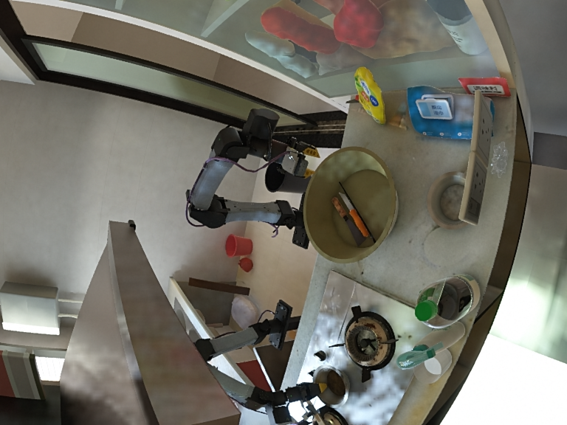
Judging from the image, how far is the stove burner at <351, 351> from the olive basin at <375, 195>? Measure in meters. 0.490 metres
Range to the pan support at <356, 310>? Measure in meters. 0.783 metres
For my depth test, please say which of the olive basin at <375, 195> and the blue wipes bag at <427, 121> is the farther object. the olive basin
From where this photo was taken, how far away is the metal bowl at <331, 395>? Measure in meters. 0.818 metres
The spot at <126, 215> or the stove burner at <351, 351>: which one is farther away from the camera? the spot at <126, 215>
